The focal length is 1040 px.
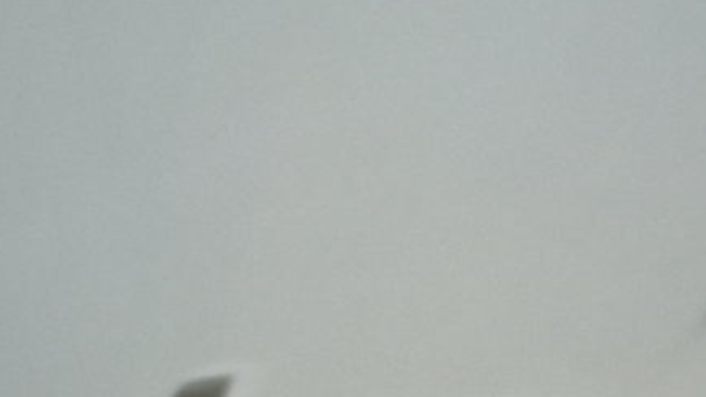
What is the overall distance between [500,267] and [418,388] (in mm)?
34

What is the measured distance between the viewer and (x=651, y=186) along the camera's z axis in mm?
171

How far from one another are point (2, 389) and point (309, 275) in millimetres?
47

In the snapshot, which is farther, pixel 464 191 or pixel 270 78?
pixel 464 191

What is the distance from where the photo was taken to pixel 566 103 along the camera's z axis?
0.485ft

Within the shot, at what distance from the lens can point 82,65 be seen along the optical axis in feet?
0.381

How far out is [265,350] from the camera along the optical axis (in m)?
0.168

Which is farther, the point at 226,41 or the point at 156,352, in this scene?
the point at 156,352

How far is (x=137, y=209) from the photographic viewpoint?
135 millimetres

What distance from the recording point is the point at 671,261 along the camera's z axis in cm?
19.1

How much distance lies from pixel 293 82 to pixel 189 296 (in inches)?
1.60

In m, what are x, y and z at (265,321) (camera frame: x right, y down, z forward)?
(-0.013, 0.019, 0.162)

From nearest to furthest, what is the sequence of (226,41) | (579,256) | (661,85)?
(226,41)
(661,85)
(579,256)

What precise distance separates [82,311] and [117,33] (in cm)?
4.8

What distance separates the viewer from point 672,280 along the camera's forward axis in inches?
7.73

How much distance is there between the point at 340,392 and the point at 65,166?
0.078 metres

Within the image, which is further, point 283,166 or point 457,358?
point 457,358

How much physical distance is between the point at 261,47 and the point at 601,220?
0.076m

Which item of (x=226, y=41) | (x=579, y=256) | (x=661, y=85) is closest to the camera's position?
(x=226, y=41)

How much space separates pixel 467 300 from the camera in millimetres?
177

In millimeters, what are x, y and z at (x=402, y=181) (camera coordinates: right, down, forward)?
(7, -2, 149)

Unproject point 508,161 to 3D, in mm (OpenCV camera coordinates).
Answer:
(23, -5, 153)

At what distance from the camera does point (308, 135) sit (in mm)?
136
